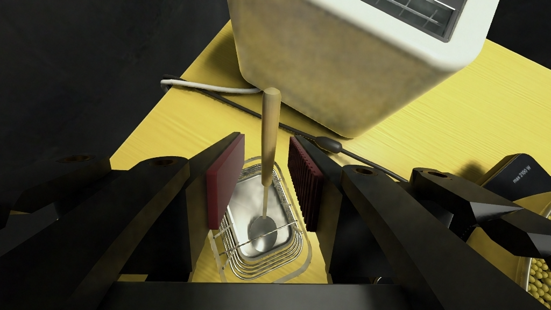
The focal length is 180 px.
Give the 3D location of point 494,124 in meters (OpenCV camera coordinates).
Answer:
(0.358, -0.050, 0.297)

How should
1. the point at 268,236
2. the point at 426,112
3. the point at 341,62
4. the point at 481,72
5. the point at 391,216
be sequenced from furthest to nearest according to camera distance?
the point at 481,72 > the point at 426,112 > the point at 268,236 > the point at 341,62 > the point at 391,216

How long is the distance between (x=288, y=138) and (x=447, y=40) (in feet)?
0.600

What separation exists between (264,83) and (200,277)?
26.2 centimetres

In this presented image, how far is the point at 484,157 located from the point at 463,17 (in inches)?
10.33

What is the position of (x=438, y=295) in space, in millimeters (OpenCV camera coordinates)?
(14, 12, 16)

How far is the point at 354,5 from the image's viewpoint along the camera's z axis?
0.417 feet

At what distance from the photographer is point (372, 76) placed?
0.155 m

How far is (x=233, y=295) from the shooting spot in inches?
0.76

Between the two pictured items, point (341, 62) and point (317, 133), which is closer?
point (341, 62)

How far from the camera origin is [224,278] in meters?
0.138

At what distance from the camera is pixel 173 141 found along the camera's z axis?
0.257 metres

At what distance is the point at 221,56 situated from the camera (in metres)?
0.296

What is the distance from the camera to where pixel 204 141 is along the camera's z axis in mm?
260

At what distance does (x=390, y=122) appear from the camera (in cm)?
28.6

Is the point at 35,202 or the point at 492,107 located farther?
the point at 492,107

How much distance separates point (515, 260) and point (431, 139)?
7.66 inches
